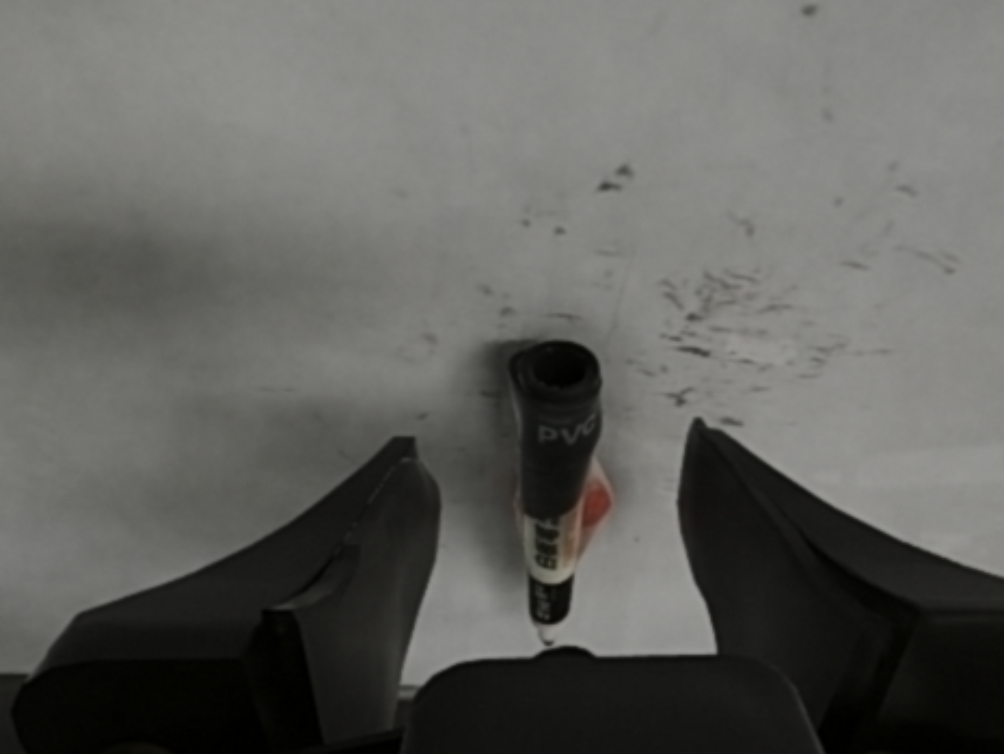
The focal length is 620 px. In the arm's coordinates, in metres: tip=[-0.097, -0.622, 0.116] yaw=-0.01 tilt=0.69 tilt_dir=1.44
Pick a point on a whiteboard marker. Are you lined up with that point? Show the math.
Whiteboard marker: pixel (564, 422)
Spot straight below the gripper: (549, 480)
Error right in the picture: about 0.002 m
Error up in the picture: about 0.011 m
Picture right, in the arm's axes = (cos(yaw), sin(yaw)) = (cos(-0.01), sin(-0.01)) = (1.000, -0.010)
Picture up, in the arm's axes = (-sin(yaw), cos(yaw)) = (0.010, 1.000)
Move = error right * picture right + error up * picture up = 0.002 * (1.000, -0.010) + 0.011 * (0.010, 1.000) = (0.002, 0.011) m
Goal = tip + move = (-0.097, -0.622) + (0.002, 0.011) = (-0.095, -0.611) m
Distance to move = sqrt(0.002^2 + 0.011^2) = 0.011 m
Lined up (within 0.02 m)? 0.011 < 0.02, so yes
